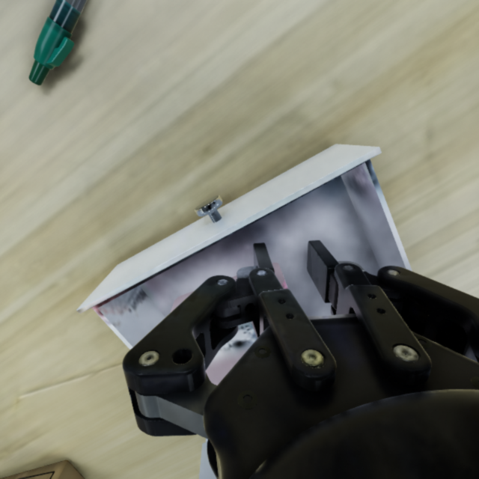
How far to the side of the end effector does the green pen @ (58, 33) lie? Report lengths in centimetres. 11.8cm to the left
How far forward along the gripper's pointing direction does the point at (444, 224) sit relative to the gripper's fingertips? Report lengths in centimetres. Roughly 1.7cm
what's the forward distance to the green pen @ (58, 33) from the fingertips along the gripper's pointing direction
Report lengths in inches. Roughly 0.3in
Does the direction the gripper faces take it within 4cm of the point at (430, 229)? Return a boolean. False
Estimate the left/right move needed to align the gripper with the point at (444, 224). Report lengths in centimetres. 11.1cm to the right
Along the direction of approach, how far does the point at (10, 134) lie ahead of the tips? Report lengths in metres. Roughly 0.018m
